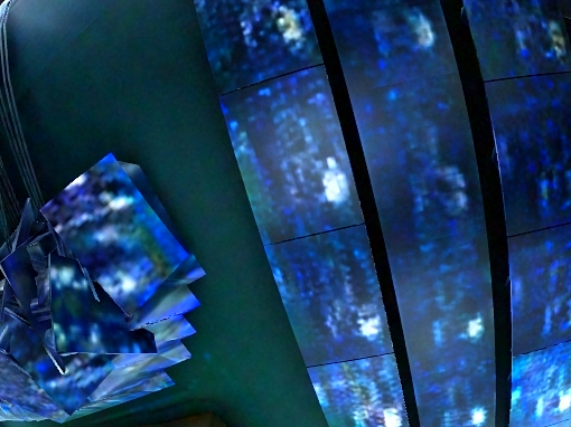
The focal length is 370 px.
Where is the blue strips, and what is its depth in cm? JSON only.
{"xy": [436, 240], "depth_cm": 9.4}
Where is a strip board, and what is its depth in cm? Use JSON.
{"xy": [544, 320], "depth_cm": 10.0}
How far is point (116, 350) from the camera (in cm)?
9.5
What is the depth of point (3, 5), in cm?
10.2
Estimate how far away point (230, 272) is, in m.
0.116
